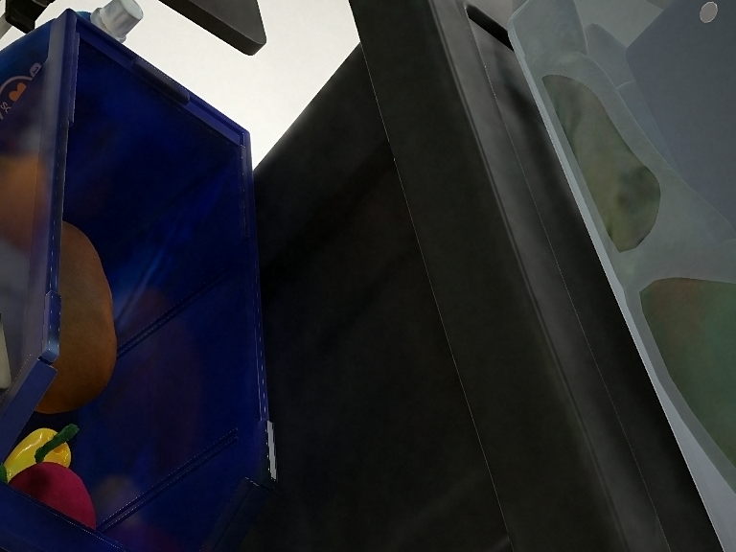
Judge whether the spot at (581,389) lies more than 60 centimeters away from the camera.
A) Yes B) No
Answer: A
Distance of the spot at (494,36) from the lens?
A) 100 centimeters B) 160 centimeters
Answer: A
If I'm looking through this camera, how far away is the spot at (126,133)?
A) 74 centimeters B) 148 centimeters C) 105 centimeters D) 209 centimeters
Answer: C
